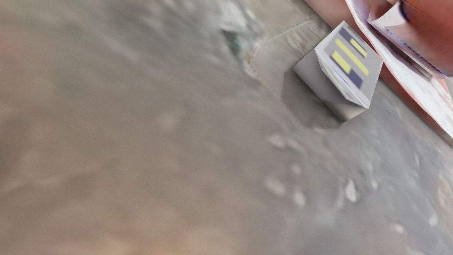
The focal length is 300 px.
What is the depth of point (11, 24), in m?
0.110
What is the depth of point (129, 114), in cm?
12.1
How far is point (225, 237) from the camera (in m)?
0.123
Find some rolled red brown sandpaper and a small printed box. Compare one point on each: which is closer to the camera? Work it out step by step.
Rolled red brown sandpaper: at (427, 24), depth ≈ 23.5 cm
Small printed box: at (349, 87), depth ≈ 17.9 cm
Comparison: 17.9 < 23.5
Answer: small printed box
